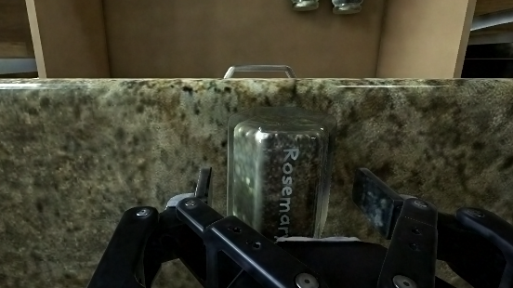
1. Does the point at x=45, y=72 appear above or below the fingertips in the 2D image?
above
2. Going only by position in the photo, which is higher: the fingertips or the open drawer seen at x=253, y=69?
the open drawer seen at x=253, y=69
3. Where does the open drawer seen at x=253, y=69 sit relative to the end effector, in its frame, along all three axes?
left by 0.007 metres / up by 0.060 metres / forward by 0.131 metres
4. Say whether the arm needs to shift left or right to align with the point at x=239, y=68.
left
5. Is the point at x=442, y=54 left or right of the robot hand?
right
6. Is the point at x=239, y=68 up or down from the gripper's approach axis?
up
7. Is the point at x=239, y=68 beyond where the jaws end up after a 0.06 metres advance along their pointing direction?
yes
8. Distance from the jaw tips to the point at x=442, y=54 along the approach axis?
0.276 metres
